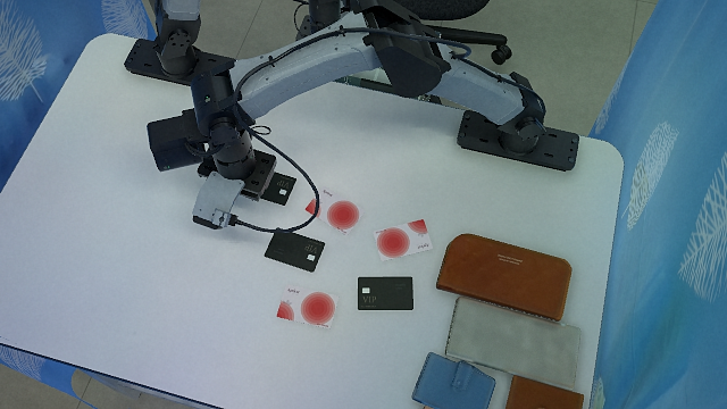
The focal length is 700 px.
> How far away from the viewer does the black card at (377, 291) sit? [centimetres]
108.5
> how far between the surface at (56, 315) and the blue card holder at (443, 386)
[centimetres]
60.4
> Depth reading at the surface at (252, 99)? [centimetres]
84.9
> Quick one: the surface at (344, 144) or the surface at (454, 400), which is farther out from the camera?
surface at (344, 144)
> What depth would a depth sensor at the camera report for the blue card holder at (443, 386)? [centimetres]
100.9
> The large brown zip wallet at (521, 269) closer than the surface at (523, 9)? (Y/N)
Y
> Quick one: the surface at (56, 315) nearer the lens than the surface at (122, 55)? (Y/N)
Y
